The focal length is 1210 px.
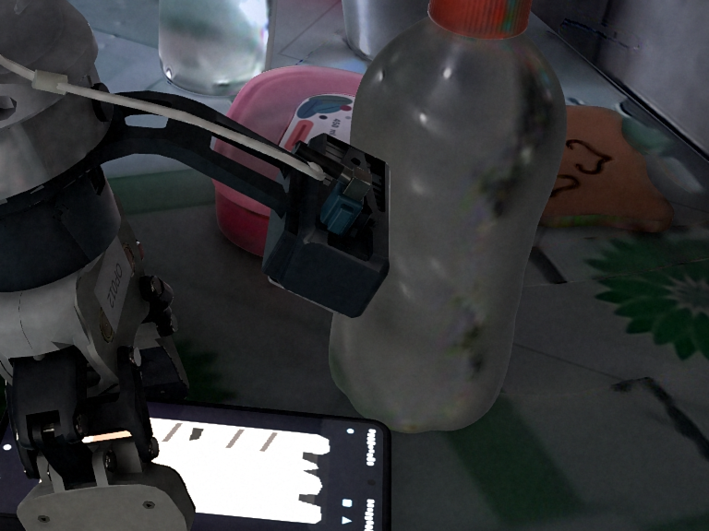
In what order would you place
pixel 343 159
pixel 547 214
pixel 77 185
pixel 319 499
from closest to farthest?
pixel 77 185
pixel 343 159
pixel 319 499
pixel 547 214

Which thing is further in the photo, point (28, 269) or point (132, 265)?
point (132, 265)

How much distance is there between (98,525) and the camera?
431 millimetres

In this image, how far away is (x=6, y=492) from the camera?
462mm

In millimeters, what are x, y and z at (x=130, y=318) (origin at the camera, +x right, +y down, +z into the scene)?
(-82, 19, 443)

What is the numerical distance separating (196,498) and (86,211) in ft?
0.44

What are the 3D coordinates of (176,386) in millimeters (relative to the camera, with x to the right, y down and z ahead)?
(-76, 52, 513)

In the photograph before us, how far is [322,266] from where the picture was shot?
1.312ft

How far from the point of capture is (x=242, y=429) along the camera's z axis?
505mm

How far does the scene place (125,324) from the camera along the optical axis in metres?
0.44

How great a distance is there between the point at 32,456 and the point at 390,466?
14.6 cm

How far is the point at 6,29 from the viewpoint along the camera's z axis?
1.287ft

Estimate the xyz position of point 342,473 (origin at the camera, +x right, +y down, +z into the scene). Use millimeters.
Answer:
(-5, 85, 490)

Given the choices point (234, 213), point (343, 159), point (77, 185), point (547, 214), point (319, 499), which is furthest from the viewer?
point (547, 214)

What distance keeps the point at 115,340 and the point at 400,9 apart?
18.52 inches

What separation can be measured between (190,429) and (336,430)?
0.06m

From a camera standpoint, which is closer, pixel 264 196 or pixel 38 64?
pixel 38 64

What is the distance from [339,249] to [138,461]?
0.11 m

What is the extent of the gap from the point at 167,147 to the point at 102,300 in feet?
0.20

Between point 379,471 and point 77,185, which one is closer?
point 77,185

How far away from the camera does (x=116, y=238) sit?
1.447 ft

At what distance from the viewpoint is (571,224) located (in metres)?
0.72

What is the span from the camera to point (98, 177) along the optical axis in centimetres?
41.1
